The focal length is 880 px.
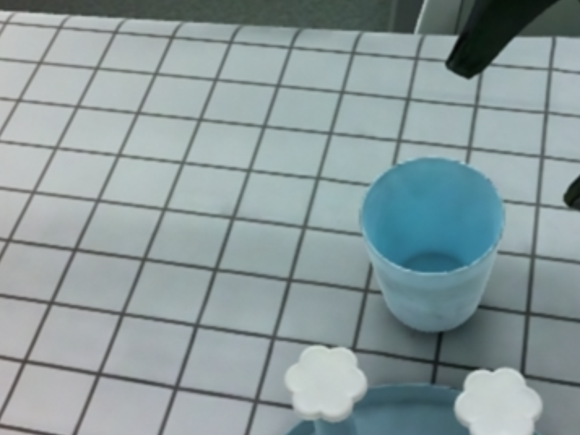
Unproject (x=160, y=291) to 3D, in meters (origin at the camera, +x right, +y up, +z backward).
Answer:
(-0.079, -0.045, -0.547)

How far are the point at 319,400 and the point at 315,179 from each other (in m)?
0.252

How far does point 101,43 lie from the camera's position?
0.685 metres

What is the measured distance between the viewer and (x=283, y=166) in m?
0.591

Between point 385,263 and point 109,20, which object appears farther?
point 109,20

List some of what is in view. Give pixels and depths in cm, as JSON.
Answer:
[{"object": "blue cup", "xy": [444, 258], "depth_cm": 52.9}]

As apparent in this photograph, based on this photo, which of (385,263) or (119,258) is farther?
(119,258)

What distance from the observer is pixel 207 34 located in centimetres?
67.6

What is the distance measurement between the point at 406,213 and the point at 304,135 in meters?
0.127

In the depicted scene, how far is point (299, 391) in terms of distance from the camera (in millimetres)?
350

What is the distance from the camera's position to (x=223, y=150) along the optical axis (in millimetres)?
606

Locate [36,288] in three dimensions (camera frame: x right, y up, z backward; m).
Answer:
(-0.158, -0.044, -0.561)

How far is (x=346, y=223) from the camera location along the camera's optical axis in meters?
0.558

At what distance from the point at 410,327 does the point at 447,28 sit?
0.508 metres

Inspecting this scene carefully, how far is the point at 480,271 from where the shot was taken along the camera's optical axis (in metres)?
0.446

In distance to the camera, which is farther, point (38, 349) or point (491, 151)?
point (491, 151)

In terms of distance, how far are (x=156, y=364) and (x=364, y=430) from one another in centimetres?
12.8

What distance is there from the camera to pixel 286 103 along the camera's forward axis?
0.624 metres
